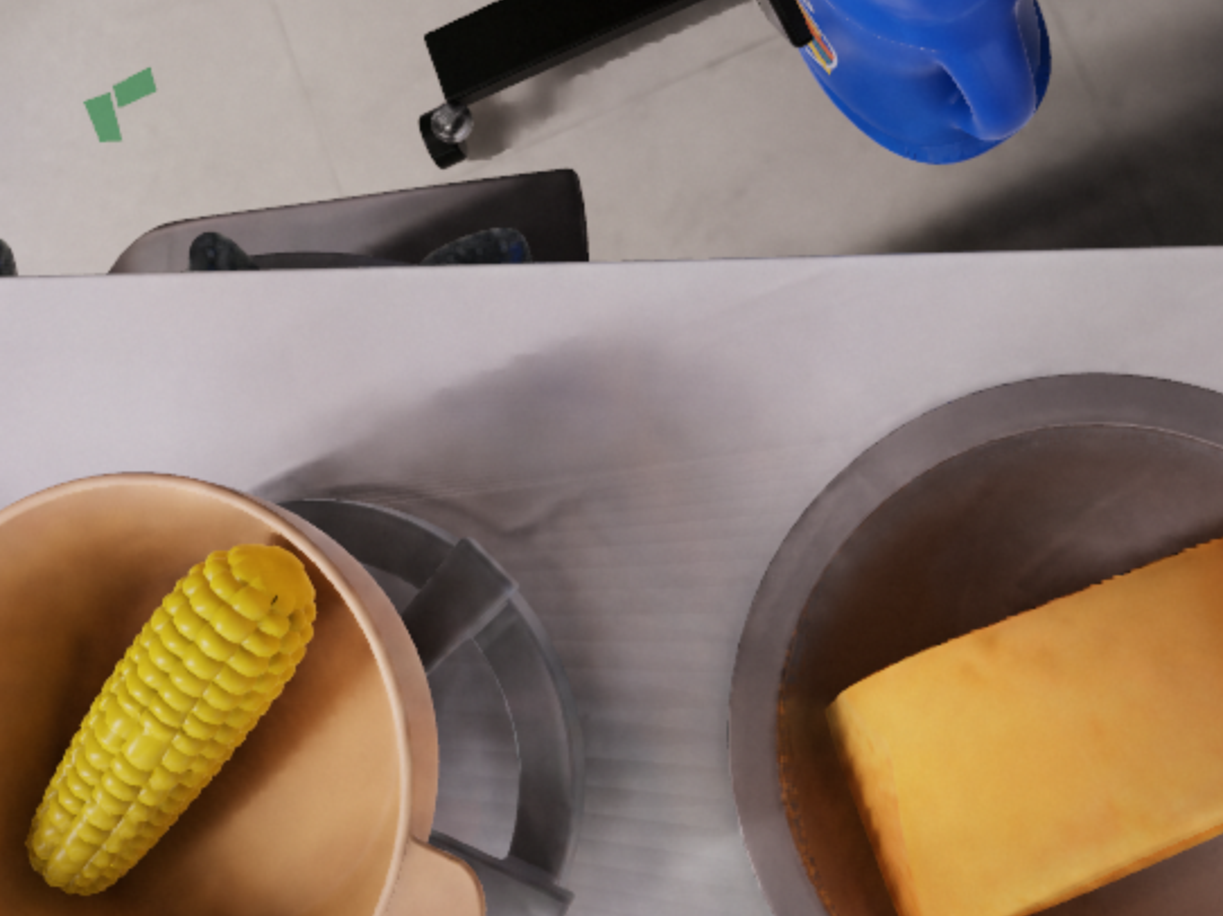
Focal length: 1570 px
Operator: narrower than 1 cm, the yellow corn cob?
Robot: No.
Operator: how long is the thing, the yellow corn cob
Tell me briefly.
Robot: Somewhere around 8.7 cm.
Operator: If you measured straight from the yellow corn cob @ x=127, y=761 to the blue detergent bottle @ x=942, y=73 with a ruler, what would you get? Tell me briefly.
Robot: About 22.0 cm, straight-line.
